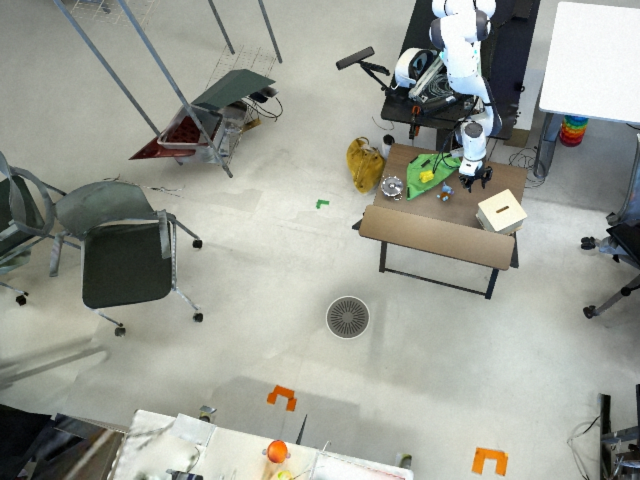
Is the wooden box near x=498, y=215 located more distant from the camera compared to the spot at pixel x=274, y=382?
No.

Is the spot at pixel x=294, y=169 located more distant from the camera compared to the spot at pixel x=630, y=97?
Yes.

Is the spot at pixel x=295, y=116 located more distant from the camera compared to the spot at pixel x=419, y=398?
Yes.

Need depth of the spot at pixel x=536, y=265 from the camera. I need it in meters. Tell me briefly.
Maybe 3.17 meters.

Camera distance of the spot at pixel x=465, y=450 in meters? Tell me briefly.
I'd estimate 2.88 meters.

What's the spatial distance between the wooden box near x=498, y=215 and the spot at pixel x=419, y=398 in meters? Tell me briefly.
About 1.09 meters.

